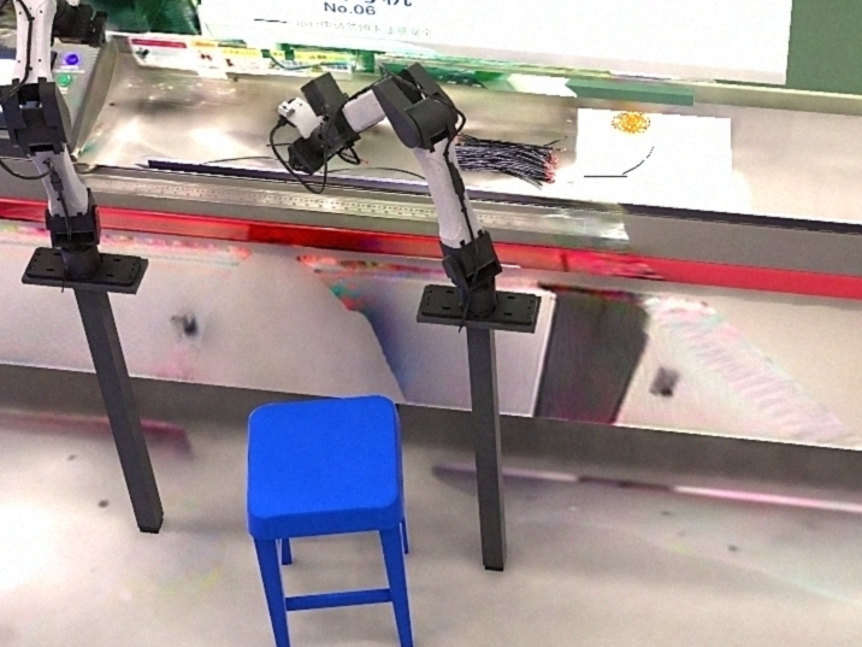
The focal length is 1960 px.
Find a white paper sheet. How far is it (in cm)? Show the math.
Pixel: (707, 176)
Endpoints: (576, 150), (730, 161)
Apparent size = sqrt((730 - 576)**2 + (161 - 150)**2) = 154 px
True size ~ 29.7 cm
Distance from the camera = focal length * true size / apparent size = 1960 * 29.7 / 154 = 378.0 cm
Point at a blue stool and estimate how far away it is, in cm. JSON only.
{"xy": [360, 478], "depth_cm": 354.0}
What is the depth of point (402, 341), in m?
3.88
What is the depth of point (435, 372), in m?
3.93
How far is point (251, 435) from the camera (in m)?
3.62
